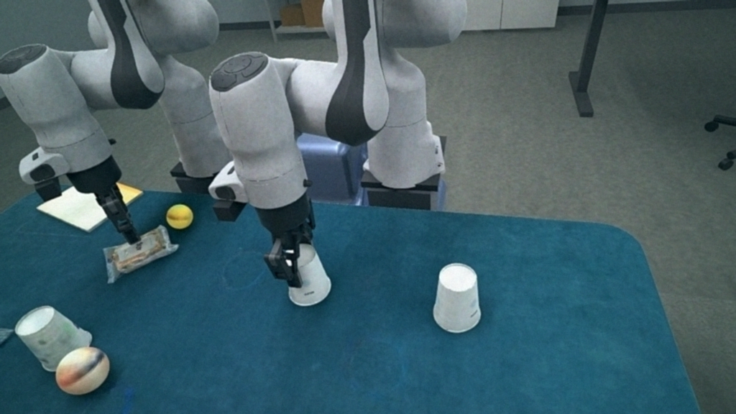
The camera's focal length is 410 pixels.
**Question:** Which one is closer up, the spot at (604,346) or the spot at (85,307)?
**Answer:** the spot at (604,346)

**Question:** The snack packet at (124,259) vs the cream-orange ball at (77,365): is the first one nearer the camera? Reply YES or NO.
**Answer:** NO

**Question:** Compute the norm of the vector from the snack packet at (124,259) to the cream-orange ball at (77,365). Roughly is fine.
**Answer:** 25 cm

**Question:** Would you say the white paper cup at (42,330) or the spot at (63,214) is farther from the camera?
**Answer:** the spot at (63,214)

**Question:** Is the spot at (217,203) nearer than 40 cm to the camera or not? Reply YES or NO.
**Answer:** NO

**Question:** How far from the camera would you say the spot at (490,346) is? Roughly is fine.
**Answer:** 59 cm

**Question:** What's the distance from my viewpoint to the spot at (258,362)? Roughly is fine.
**Answer:** 61 cm

**Question:** What is the depth value of the spot at (474,284)? Roughly is fine.
**Answer:** 57 cm

